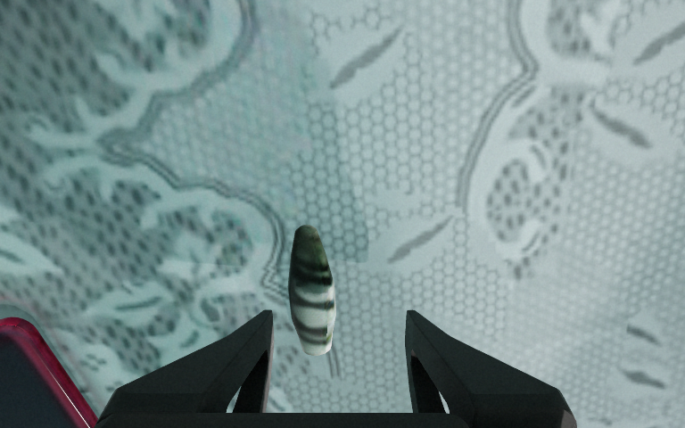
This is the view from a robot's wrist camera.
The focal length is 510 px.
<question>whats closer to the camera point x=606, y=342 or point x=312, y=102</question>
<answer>Point x=312, y=102 is nearer.</answer>
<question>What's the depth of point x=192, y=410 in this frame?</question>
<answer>Around 9.6 cm.</answer>
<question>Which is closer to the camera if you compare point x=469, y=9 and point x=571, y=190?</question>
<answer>point x=469, y=9</answer>
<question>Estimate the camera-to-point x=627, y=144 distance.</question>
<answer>18.6 cm, roughly.</answer>
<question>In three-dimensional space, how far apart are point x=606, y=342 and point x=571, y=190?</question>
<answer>That's roughly 7.6 cm.</answer>
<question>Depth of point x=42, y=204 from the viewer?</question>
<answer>Estimated at 18.9 cm.</answer>
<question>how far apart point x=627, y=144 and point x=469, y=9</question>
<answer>approx 7.8 cm</answer>
